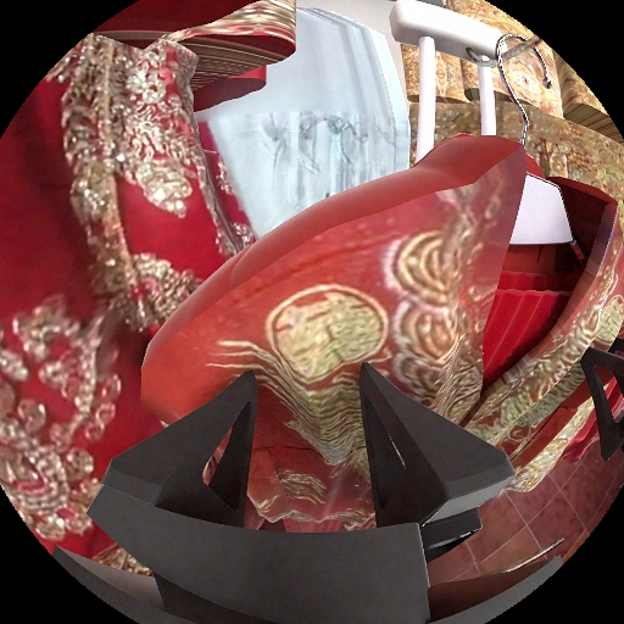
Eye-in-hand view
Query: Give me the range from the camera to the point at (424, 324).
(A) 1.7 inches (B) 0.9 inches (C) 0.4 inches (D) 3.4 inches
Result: (D)
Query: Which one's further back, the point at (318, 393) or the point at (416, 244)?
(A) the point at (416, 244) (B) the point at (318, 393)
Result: (B)
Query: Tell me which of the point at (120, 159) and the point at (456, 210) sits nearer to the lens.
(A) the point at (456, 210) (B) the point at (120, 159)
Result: (A)
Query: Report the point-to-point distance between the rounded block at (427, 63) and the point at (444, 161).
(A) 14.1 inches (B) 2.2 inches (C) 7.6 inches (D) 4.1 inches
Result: (D)
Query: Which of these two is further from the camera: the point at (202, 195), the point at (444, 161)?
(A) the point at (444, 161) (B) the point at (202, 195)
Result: (B)
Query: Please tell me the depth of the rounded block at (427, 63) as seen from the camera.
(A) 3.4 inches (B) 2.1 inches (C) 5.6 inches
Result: (A)
